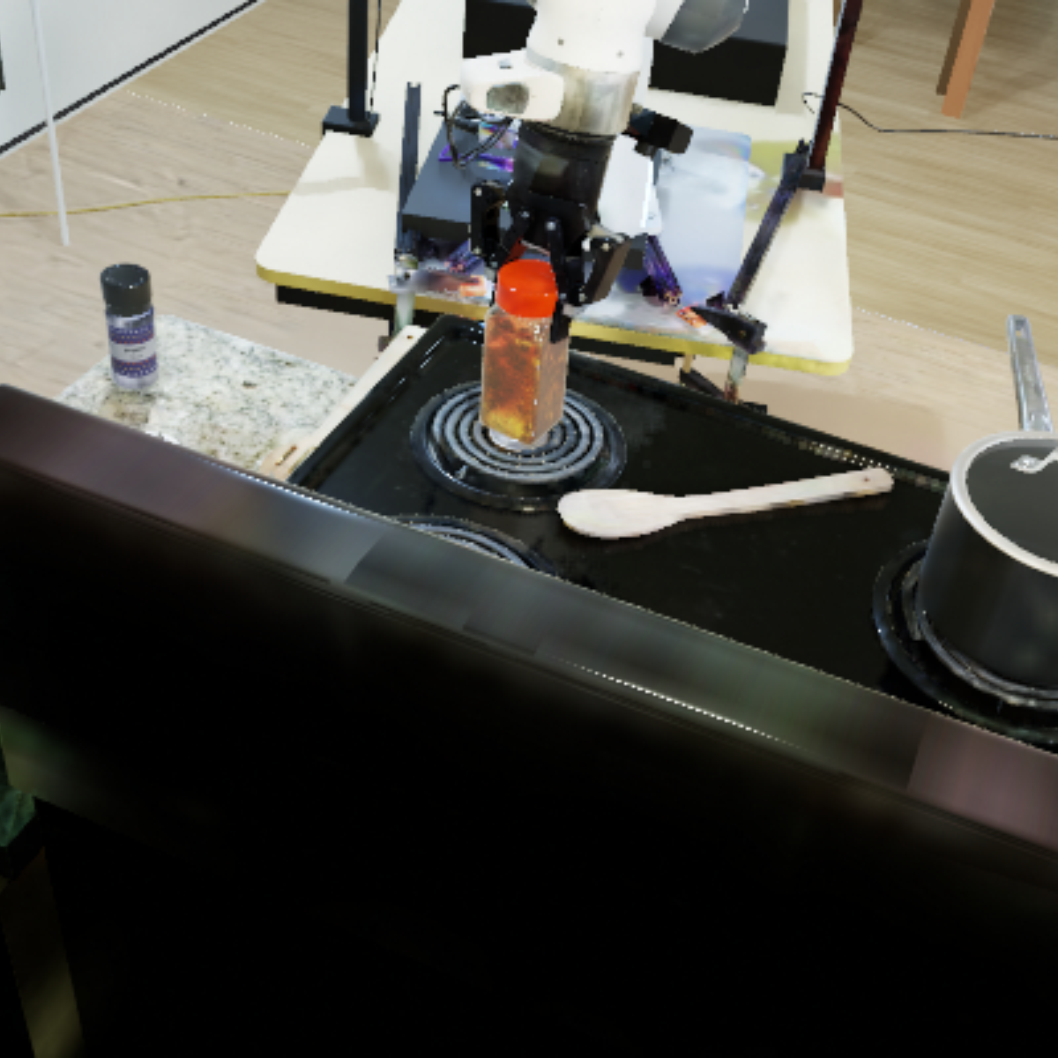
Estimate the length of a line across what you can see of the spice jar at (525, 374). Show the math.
Actual span ~ 7.1 cm
Endpoints: (481, 372), (565, 377)
Span in the image = sqrt((565 - 481)**2 + (377 - 372)**2) = 84 px
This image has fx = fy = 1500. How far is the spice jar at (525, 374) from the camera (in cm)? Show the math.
Depth = focal length * actual span / span in the image = 1500 * 7.1 / 84 = 126.8 cm
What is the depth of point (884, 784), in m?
0.67
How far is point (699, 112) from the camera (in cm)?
202.9
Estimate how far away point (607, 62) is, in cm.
109.1
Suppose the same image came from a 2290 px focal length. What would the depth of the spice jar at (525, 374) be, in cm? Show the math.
Depth = focal length * actual span / span in the image = 2290 * 7.1 / 84 = 193.6 cm
